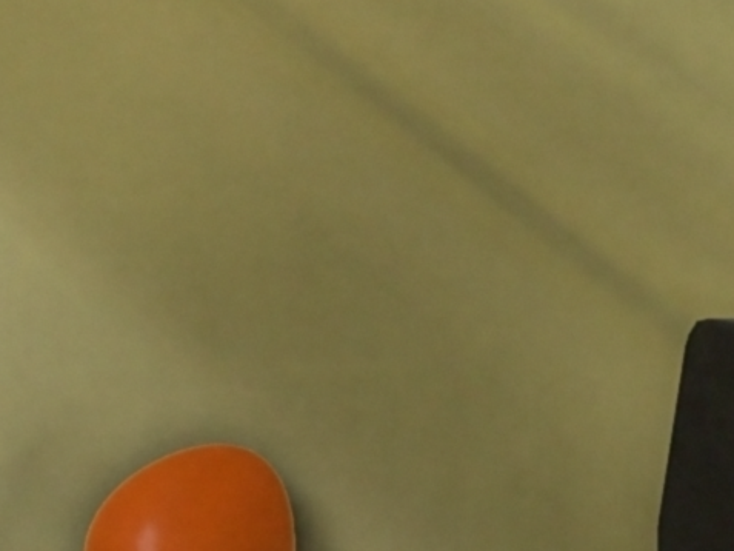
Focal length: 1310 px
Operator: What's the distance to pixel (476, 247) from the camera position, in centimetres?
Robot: It's 11.8 centimetres away.
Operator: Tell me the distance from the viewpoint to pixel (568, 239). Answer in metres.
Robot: That's 0.119 metres.
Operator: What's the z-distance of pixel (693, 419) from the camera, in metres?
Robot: Around 0.068 metres.
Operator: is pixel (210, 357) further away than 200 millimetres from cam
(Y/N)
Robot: N
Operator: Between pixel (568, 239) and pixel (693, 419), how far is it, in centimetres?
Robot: Around 5.2 centimetres.
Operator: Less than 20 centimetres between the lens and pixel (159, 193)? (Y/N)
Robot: Y
